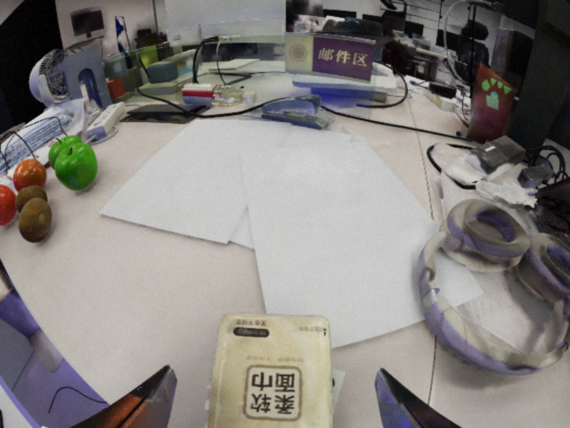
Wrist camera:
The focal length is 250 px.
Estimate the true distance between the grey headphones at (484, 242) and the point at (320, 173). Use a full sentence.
Measured in 3D, the distance from the grey headphones at (484, 242) to the point at (320, 173) is 8.7 inches.
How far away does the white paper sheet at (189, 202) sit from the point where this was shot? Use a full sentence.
In camera coordinates, the white paper sheet at (189, 202) has a depth of 11.6 inches.
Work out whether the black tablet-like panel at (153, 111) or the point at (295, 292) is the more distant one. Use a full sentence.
Comparing how far the black tablet-like panel at (153, 111) and the point at (295, 292) are from the camera, the farther is the black tablet-like panel at (153, 111).
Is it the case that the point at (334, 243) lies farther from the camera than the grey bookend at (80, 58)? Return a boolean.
false
